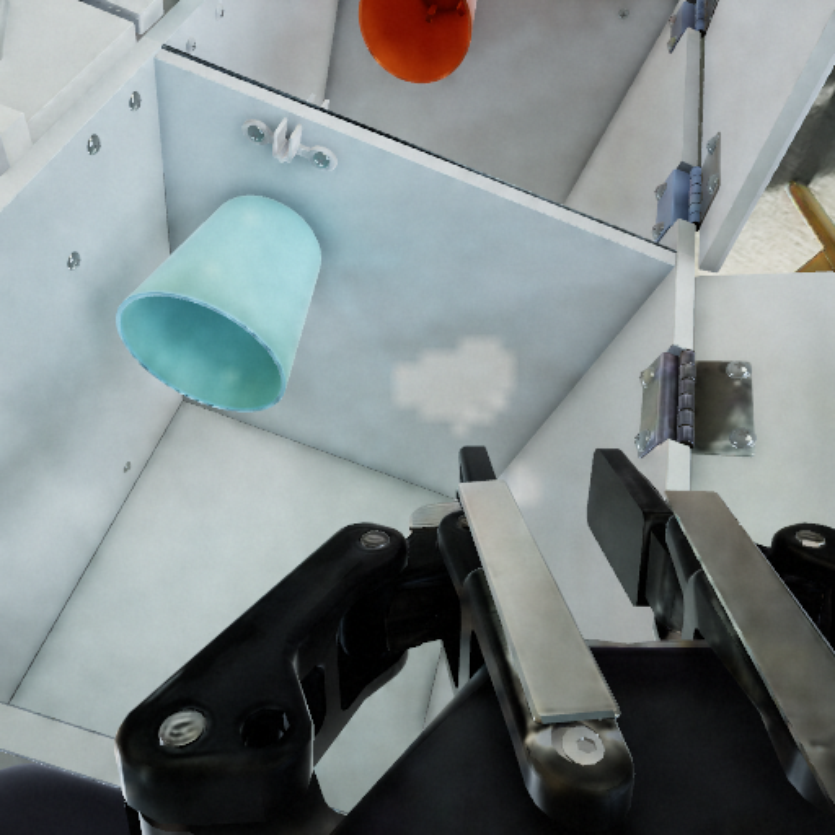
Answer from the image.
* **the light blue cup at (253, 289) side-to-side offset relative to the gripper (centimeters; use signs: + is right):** -10.0
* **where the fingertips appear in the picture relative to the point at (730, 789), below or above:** above
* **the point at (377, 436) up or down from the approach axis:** down
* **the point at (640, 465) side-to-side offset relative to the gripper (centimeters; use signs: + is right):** +5.3
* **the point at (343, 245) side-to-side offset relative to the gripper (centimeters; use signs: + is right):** -6.9
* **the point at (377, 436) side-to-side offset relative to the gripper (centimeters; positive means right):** -6.0
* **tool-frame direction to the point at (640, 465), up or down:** down
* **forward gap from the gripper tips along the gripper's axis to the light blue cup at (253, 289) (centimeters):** 12.1
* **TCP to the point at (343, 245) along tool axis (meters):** 0.185
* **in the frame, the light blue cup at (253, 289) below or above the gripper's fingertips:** above
